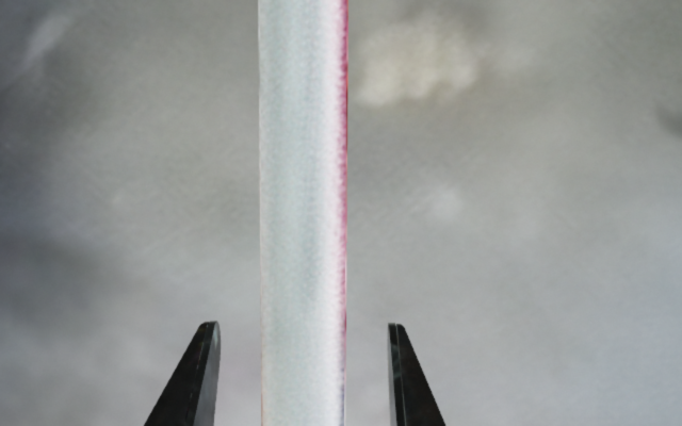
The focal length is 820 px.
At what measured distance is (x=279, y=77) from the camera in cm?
12.6

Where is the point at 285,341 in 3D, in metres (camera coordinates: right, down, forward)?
(-0.009, 0.021, 0.132)

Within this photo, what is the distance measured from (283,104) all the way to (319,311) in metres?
0.034

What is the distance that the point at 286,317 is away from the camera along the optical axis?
5.18 inches

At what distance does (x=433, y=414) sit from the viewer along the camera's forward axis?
0.113 meters

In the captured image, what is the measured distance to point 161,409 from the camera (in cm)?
11.4

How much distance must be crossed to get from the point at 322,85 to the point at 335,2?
0.042 ft

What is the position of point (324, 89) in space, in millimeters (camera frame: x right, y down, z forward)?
(-3, -19, 127)

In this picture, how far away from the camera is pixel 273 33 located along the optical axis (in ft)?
0.412

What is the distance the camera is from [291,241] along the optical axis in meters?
0.130

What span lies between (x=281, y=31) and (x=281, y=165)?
21 mm

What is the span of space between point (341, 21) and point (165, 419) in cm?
6.4

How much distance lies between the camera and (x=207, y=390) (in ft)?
0.402

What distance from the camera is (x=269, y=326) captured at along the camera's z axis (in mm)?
132

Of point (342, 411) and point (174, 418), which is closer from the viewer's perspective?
point (174, 418)
